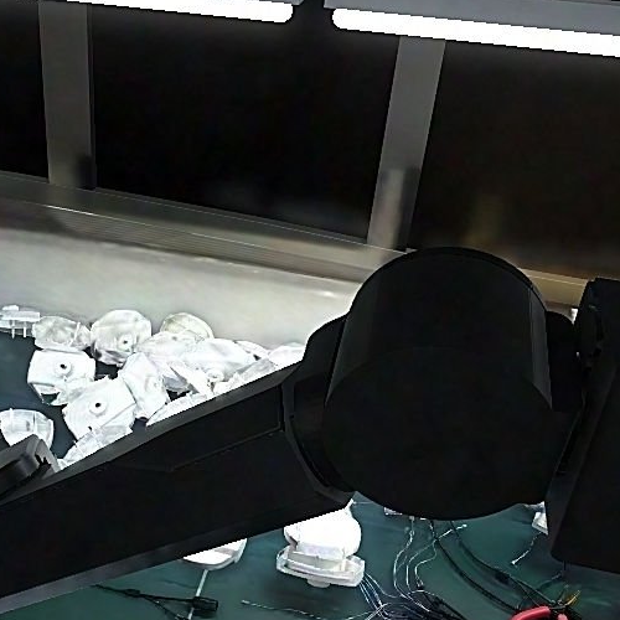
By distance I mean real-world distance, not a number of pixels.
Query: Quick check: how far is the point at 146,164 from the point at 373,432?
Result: 3.8 ft.
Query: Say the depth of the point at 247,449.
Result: 1.6 ft.
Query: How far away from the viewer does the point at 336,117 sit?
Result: 4.7 ft.
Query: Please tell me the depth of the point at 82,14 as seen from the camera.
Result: 4.5 ft.
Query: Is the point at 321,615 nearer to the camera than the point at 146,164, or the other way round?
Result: The point at 321,615.
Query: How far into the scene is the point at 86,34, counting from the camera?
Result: 4.6 ft.
